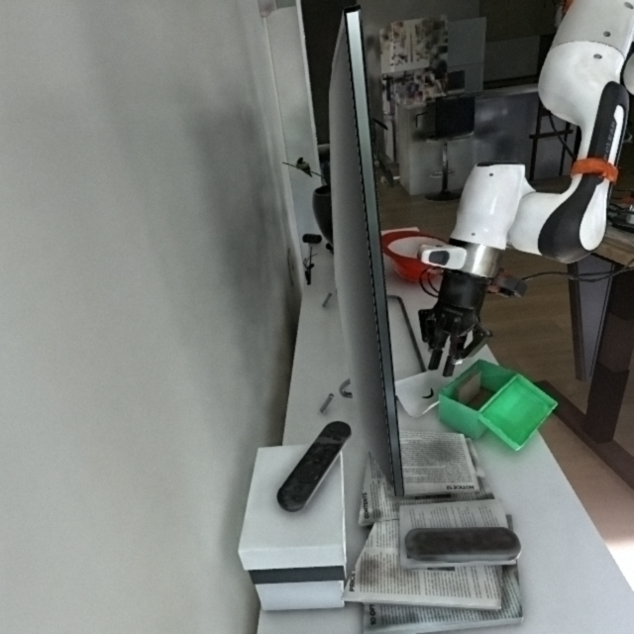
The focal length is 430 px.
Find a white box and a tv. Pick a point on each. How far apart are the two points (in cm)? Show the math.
White box: pixel (281, 557), depth: about 46.6 cm
Tv: pixel (352, 220), depth: about 46.8 cm
Offset across the image: about 37.2 cm
Depth offset = 46.8 - 46.6 = 0.2 cm
Straight-line distance = sqrt(offset across the image^2 + depth offset^2) = sqrt(37.2^2 + 0.2^2) = 37.2 cm
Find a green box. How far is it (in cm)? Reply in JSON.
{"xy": [503, 413], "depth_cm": 73.8}
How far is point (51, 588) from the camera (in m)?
0.230
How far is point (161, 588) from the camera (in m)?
0.351
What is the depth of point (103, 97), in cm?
34.6
